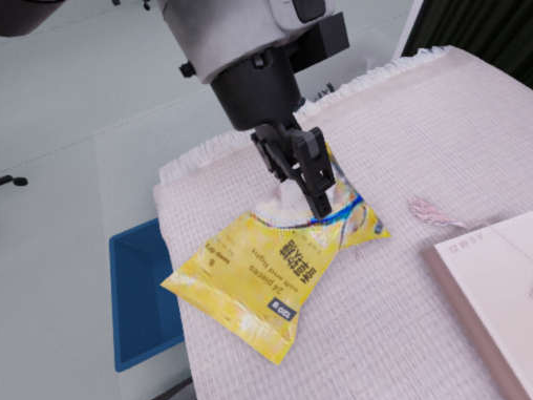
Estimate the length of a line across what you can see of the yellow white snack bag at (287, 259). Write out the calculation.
Physical size ≈ 23.8 cm
Opposite edges: (220, 323), (358, 193)
Size in pixels = √((358 − 220)² + (323 − 193)²) = 190 px
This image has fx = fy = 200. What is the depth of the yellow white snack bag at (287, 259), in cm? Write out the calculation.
Distance = focal length × physical size ÷ size in pixels = 200 × 23.8 ÷ 190 = 25.1 cm
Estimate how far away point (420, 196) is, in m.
0.322
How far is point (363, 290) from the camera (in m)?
0.272
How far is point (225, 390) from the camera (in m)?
0.238
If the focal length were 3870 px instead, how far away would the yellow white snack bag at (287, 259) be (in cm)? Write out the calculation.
Distance = focal length × physical size ÷ size in pixels = 3870 × 23.8 ÷ 190 = 484.8 cm
